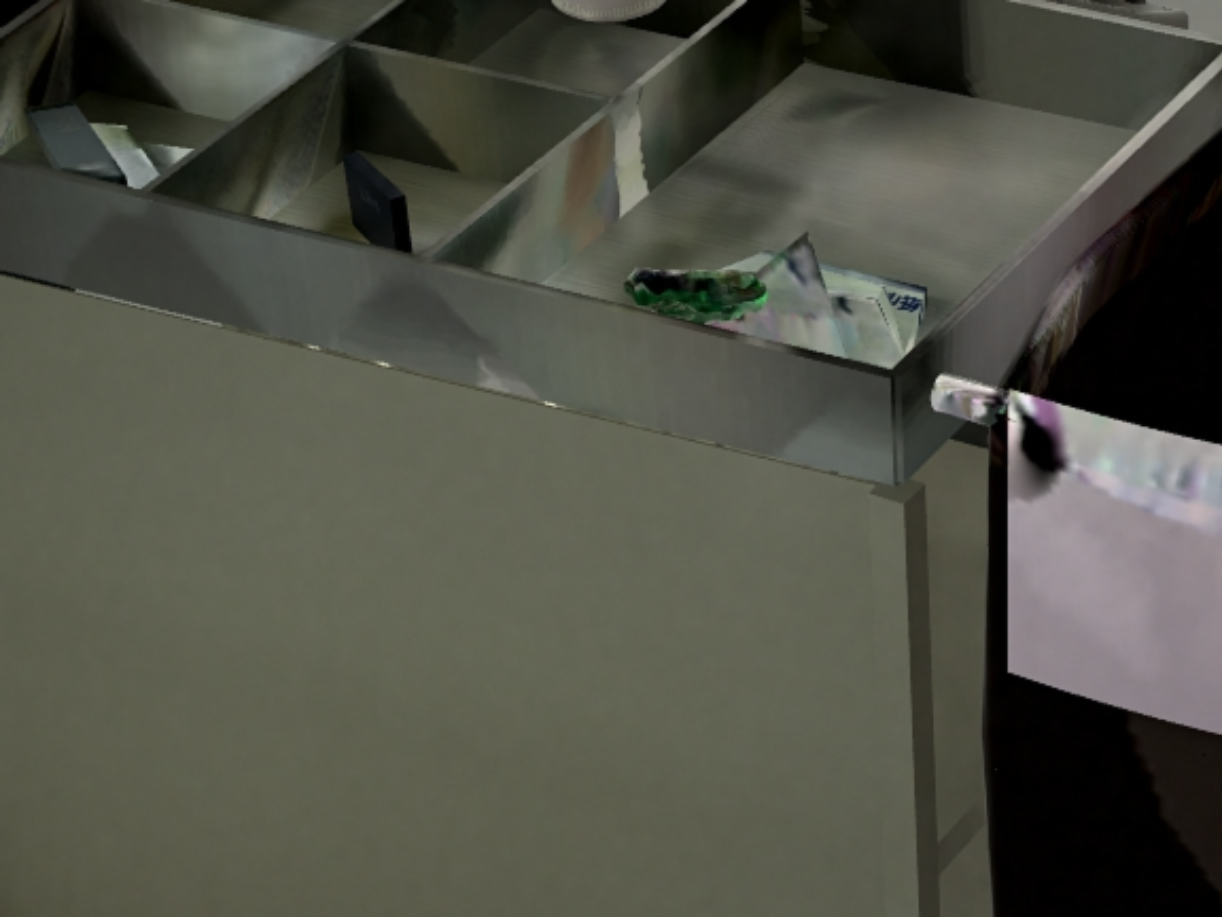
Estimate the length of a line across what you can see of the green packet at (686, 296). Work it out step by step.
Physical size ≈ 8.2 cm
Endpoints: (630, 296), (767, 296)
Apparent size = 767 − 630 = 137 px
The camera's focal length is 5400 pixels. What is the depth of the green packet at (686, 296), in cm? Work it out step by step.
Depth = focal length × physical size / apparent size = 5400 × 8.2 / 137 = 323.2 cm
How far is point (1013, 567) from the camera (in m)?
3.104
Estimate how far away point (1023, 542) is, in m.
3.091
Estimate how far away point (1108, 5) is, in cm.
420.2
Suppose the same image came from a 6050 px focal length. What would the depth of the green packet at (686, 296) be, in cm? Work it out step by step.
Depth = focal length × physical size / apparent size = 6050 × 8.2 / 137 = 362.1 cm
